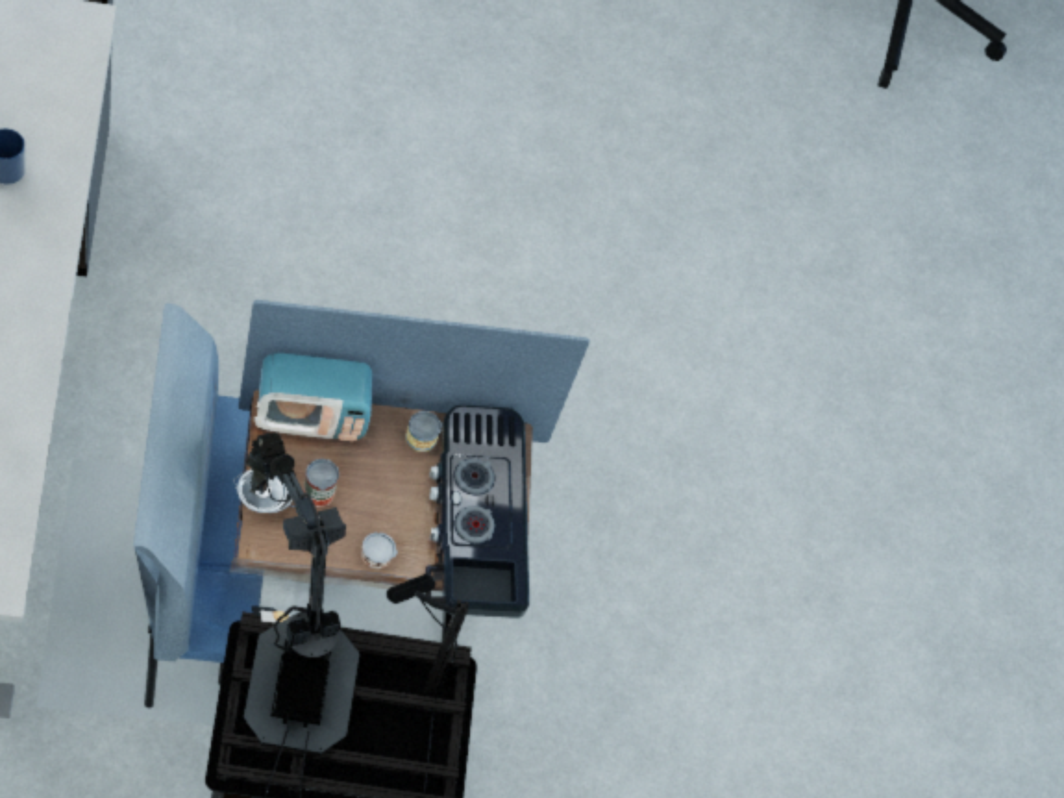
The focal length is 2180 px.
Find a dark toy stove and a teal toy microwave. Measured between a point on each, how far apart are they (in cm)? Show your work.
Dark toy stove: at (494, 563), depth ≈ 436.7 cm
Teal toy microwave: at (302, 402), depth ≈ 433.2 cm
Difference in the image plane ≈ 49.8 cm
Depth difference = 436.7 - 433.2 = 3.5 cm
Straight-line distance = sqrt(difference in the image plane^2 + depth difference^2) = sqrt(49.8^2 + 3.5^2) = 49.9 cm
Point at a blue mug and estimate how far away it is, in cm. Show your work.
Location: (13, 152)
Edges: (5, 128), (5, 184)
Size in pixels = 184 - 128 = 56 px
Real size ≈ 11.7 cm
Distance = focal length * real size / size in pixels = 2180 * 11.7 / 56 = 455.5 cm
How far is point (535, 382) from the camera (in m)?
4.455
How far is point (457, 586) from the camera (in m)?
4.355
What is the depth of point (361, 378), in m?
4.368
